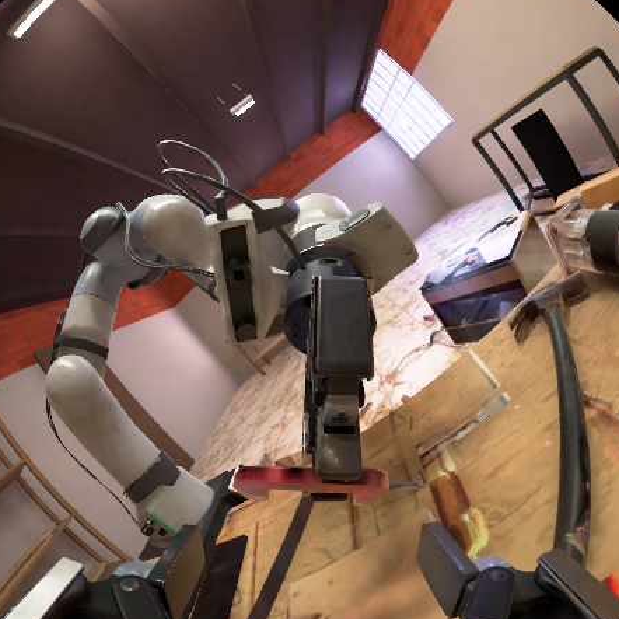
> Move the jaws to point at the red clamp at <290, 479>: how far each way (centimetres)?
0.9 cm left and 1.7 cm up.
> You're looking through the wrist camera. How would you move to aim straight at the long metal ruler (centimetres)?
4.3 cm left and 18.0 cm down.
> Should the TCP slide left or right to align with the point at <220, 212>?
Left.
